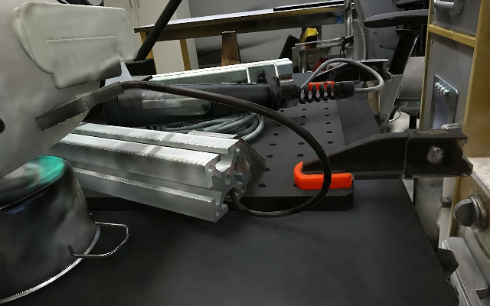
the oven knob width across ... 4 cm
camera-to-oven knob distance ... 52 cm
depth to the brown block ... 73 cm
